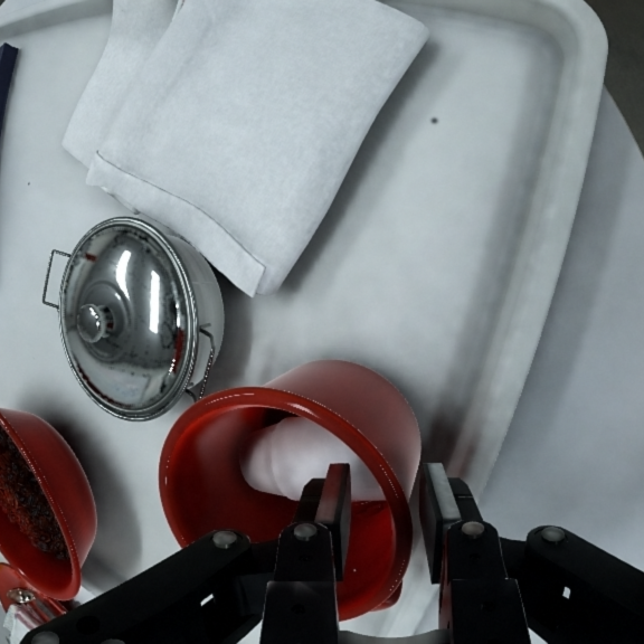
Q1. Relative to where the hand is now, is the white folded cloths at (x=255, y=101) left or right? Tell me briefly.
A1. With the gripper as reference, the white folded cloths at (x=255, y=101) sits to the left.

Q2. Relative to where the hand is now, is the lidded container at (x=201, y=299) left or right? Tell me briefly.
A2. With the gripper as reference, the lidded container at (x=201, y=299) sits to the left.

Q3. Relative to where the hand is now, is the red bowl at (x=55, y=575) left or right? Tell me briefly.
A3. With the gripper as reference, the red bowl at (x=55, y=575) sits to the left.

Q4. Relative to where the hand is now, is pixel (x=301, y=351) left or right? Tell me briefly.
A4. With the gripper as reference, pixel (x=301, y=351) sits to the left.

